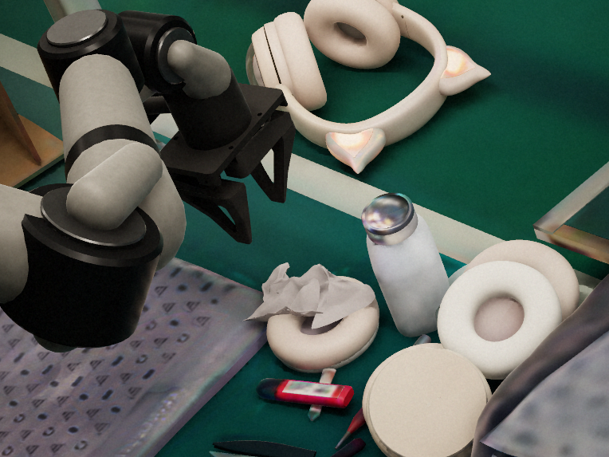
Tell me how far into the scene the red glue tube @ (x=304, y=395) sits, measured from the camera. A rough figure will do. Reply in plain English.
Around 1.5 m.
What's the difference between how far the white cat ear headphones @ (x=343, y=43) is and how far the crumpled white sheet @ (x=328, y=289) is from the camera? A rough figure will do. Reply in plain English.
The white cat ear headphones @ (x=343, y=43) is farther by 0.3 m.
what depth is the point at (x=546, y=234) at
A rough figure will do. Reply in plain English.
1.5 m, roughly.
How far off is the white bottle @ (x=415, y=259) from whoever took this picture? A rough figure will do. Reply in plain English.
About 1.5 m.
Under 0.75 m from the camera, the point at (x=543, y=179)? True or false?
false
